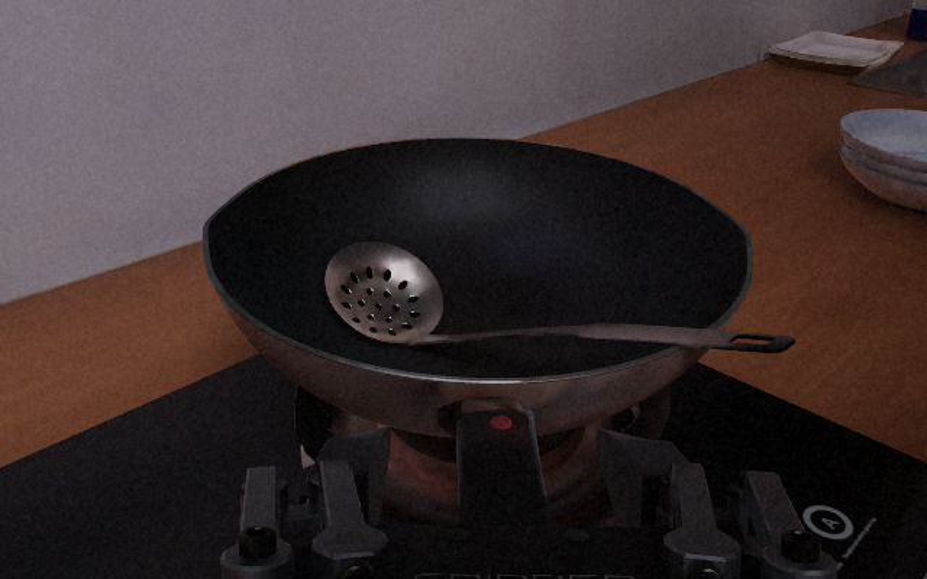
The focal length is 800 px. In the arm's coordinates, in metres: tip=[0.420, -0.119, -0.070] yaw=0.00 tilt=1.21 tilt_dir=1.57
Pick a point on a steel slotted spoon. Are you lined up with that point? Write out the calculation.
Steel slotted spoon: pixel (429, 307)
Where the gripper would land, going straight down: (490, 500)
Gap right in the picture ≈ -0.027 m
Gap up in the picture ≈ 0.248 m
Picture right, in the arm's axes = (cos(yaw), sin(yaw)) = (cos(0.00), sin(0.00)) = (1.000, 0.000)
Picture up, in the arm's axes = (-sin(yaw), cos(yaw)) = (0.000, 1.000)
Move = gap right × picture right + gap up × picture up = -0.027 × (1.000, 0.000) + 0.248 × (0.000, 1.000) = (-0.027, 0.248) m
New position = tip + move = (0.420, -0.119) + (-0.027, 0.248) = (0.393, 0.129) m
Distance to move = √((-0.027)² + 0.248²) = 0.249 m
Lined up (within 0.02 m)? 0.249 ≥ 0.02, so no
